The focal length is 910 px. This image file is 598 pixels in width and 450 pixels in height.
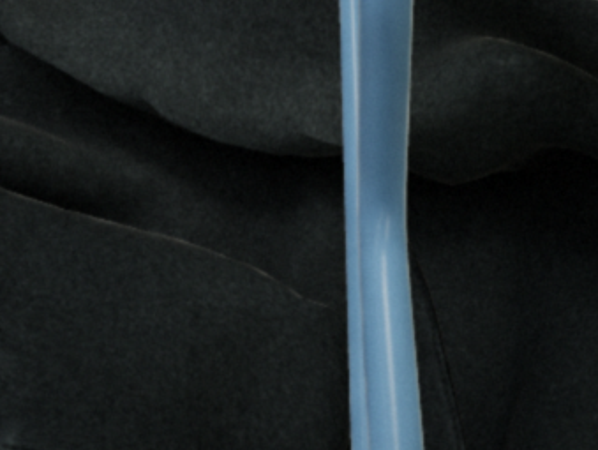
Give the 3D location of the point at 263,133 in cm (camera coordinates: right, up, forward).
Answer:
(-1.2, 3.1, 30.5)

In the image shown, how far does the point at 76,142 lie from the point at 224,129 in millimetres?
57

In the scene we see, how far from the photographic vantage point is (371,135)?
2.72 inches

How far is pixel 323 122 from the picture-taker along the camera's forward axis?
29.9 centimetres

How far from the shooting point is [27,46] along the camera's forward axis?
1.023 ft

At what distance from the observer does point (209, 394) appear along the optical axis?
25.4 cm

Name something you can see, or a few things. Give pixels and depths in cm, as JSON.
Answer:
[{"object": "light blue hanger", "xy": [381, 193], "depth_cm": 7.2}]

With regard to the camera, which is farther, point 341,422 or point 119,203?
point 119,203

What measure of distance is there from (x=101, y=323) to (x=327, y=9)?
4.97 inches

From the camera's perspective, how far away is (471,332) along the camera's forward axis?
1.063 feet

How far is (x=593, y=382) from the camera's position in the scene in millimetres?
286

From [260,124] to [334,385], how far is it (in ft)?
0.295

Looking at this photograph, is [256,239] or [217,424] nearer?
[217,424]

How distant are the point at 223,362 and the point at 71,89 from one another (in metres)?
0.126

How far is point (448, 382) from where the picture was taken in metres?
0.312

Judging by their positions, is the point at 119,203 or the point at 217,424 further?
the point at 119,203

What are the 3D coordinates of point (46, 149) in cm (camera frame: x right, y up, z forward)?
(-8.5, 2.6, 30.8)

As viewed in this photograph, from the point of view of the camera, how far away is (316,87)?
30.2 centimetres
